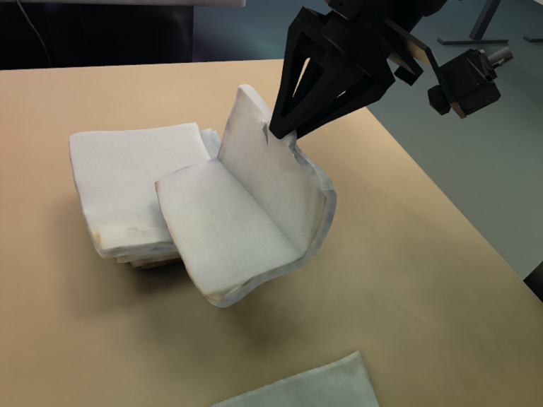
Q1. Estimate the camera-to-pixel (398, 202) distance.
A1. around 22.0 inches

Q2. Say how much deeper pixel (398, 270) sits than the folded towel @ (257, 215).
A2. around 4.5 inches

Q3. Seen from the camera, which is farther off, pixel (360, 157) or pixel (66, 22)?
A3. pixel (66, 22)

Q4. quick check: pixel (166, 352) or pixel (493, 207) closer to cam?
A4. pixel (166, 352)

